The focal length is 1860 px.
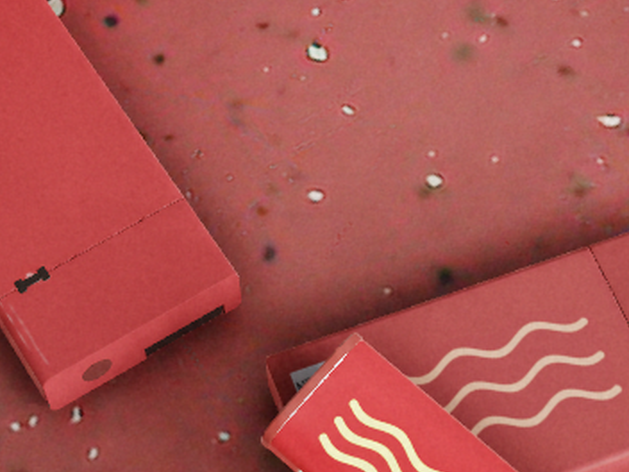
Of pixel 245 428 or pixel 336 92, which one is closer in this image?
pixel 245 428

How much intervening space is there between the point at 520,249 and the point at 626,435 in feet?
0.132

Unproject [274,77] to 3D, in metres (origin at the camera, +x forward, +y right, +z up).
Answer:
(0.317, -0.007, 0.027)

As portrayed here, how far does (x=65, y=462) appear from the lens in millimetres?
284

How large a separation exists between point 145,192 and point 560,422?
7.4 centimetres

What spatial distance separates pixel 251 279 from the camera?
29.8 cm

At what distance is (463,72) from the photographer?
1.038ft

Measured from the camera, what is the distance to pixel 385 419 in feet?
0.854

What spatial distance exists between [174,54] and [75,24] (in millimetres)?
19

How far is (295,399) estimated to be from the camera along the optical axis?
0.260m

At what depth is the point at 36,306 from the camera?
28.4 centimetres

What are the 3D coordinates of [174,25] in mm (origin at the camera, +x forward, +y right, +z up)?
(323, -24, 37)

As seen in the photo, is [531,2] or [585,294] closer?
[585,294]

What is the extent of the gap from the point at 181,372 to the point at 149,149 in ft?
0.120

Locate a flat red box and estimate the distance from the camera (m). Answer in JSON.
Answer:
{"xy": [58, 252], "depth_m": 0.289}

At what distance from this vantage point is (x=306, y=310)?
0.969 feet

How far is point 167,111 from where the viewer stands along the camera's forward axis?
0.314 metres
